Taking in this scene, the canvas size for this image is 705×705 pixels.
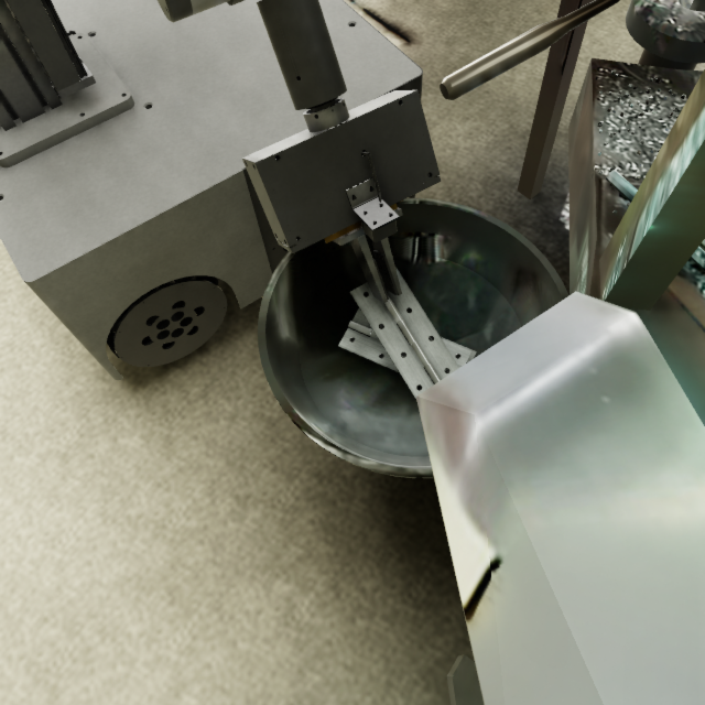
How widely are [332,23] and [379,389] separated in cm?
57.0

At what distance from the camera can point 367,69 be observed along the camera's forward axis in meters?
0.842

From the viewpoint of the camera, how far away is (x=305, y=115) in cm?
52.1

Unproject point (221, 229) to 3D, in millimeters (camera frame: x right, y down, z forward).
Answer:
(-174, -163, 826)

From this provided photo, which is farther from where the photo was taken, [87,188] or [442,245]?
[87,188]

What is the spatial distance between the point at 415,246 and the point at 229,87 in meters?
0.362

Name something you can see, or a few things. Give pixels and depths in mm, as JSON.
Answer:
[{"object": "metal handle", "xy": [452, 83], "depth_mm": 598}]

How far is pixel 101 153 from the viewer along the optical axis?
793 millimetres

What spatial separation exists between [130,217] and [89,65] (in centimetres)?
27.2

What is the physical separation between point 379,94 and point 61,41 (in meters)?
0.389

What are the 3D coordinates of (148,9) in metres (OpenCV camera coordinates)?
(-0.305, -0.511, 0.926)

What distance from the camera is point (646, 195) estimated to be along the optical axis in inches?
17.08

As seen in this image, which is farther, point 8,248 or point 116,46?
point 116,46

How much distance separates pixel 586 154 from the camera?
2.015 feet

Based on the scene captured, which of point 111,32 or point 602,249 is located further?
point 111,32

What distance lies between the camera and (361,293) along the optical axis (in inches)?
24.74

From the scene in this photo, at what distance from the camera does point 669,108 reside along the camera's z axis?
0.605 metres

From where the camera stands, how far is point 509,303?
676 mm
